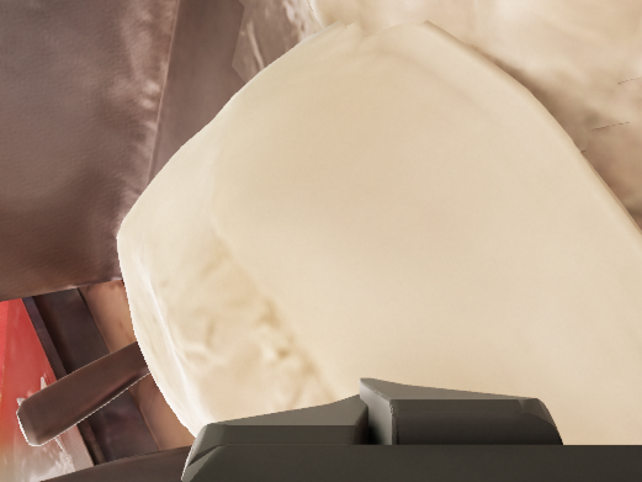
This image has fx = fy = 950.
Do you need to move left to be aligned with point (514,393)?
no
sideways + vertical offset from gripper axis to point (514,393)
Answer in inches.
right: 1.7, then down: 1.3
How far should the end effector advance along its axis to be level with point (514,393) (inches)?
3.2
